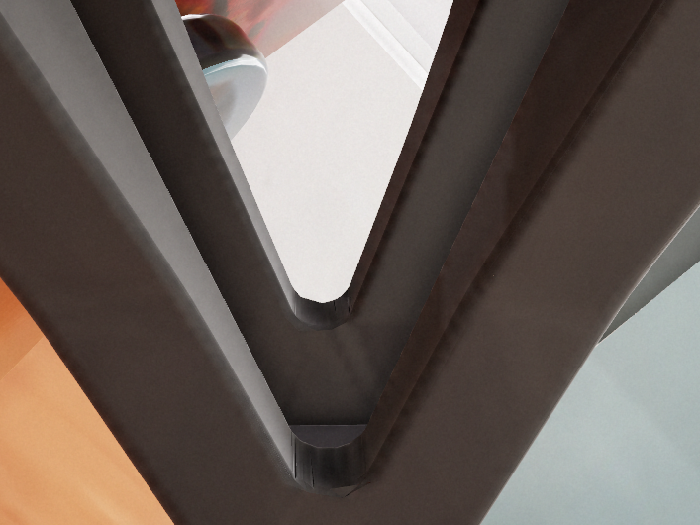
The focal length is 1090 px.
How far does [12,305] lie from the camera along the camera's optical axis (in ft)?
0.766

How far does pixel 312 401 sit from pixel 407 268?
1.6 centimetres

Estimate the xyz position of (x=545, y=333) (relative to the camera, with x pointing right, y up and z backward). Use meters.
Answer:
(0.012, -0.004, -0.068)

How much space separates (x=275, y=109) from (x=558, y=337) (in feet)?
1.172

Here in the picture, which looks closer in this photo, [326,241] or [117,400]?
[117,400]

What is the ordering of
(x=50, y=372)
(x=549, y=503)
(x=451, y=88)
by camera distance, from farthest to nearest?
(x=549, y=503) → (x=50, y=372) → (x=451, y=88)

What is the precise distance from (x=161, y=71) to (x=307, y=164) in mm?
335

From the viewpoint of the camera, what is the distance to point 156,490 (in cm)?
7.5

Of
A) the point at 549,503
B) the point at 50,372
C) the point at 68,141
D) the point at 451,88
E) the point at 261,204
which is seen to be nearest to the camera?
the point at 68,141

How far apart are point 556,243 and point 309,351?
1.57 inches

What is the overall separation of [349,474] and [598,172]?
0.030 metres

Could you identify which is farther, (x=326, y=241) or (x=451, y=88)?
(x=326, y=241)

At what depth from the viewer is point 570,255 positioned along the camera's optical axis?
0.210 feet

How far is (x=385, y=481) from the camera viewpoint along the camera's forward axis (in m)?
0.075

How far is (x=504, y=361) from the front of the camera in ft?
0.227

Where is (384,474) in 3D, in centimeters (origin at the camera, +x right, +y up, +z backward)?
(0.2, -1.5, -7.4)

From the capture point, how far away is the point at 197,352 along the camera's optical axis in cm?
6.8

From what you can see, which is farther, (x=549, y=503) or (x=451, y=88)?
(x=549, y=503)

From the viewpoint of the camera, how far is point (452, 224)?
0.095 metres

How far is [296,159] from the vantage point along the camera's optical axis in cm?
42.3

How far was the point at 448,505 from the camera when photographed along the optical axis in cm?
7.6

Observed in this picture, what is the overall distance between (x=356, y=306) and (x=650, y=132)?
1.72 inches

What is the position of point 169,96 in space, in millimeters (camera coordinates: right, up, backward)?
(-15, 14, -90)
